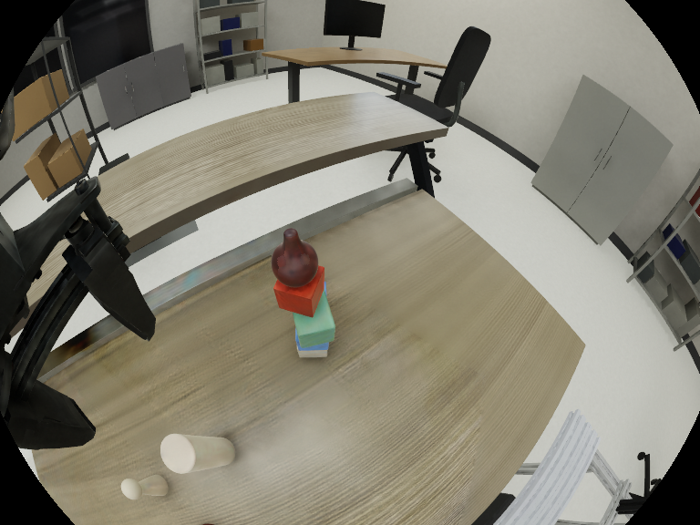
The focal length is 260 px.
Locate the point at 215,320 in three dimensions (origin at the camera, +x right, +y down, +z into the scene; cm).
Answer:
(-15.5, 6.7, 27.1)

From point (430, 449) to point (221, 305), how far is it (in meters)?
0.281

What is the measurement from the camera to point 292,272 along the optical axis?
16.0 centimetres

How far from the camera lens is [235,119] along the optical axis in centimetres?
30.7

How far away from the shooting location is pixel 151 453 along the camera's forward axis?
0.164 m

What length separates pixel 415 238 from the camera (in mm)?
378

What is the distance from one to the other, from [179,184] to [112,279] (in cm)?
19.2

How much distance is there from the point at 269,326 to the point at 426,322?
181mm

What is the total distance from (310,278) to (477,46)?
1.634 m

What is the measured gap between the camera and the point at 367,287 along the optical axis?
12.56 inches

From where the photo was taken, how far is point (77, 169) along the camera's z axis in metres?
0.754

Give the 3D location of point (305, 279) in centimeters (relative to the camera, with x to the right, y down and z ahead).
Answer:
(-2.8, 1.1, 16.7)

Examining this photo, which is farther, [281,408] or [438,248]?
[438,248]

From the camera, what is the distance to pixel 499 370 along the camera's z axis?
261 mm

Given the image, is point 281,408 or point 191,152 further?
point 191,152

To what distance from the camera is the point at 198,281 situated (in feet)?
0.981

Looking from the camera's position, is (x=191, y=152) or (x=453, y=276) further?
(x=453, y=276)
